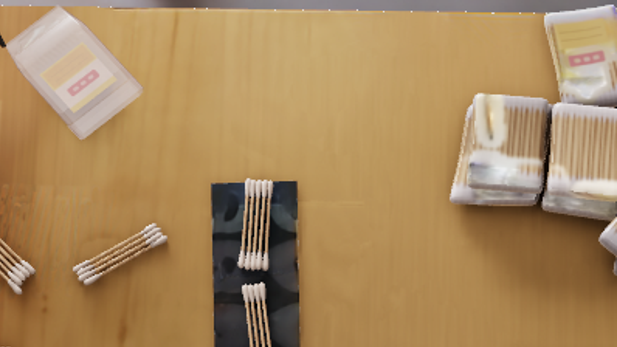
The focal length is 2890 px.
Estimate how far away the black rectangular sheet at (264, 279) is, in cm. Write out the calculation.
Real size ≈ 6.2 cm
Edges: (212, 280), (299, 279)
Size in pixels = √((299 − 212)² + (280 − 279)²) = 87 px
Distance = focal length × real size ÷ size in pixels = 2890 × 6.2 ÷ 87 = 206.0 cm
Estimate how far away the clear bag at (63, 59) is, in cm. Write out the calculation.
Real size ≈ 9.4 cm
Edges: (32, 24), (113, 116)
Size in pixels = √((113 − 32)² + (116 − 24)²) = 123 px
Distance = focal length × real size ÷ size in pixels = 2890 × 9.4 ÷ 123 = 220.9 cm
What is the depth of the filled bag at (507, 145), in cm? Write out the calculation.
Real size ≈ 7.2 cm
Edges: (504, 191), (511, 96)
Size in pixels = √((511 − 504)² + (191 − 96)²) = 95 px
Distance = focal length × real size ÷ size in pixels = 2890 × 7.2 ÷ 95 = 219.0 cm
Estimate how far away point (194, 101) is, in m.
2.125
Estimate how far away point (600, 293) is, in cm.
206.2
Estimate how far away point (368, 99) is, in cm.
211.9
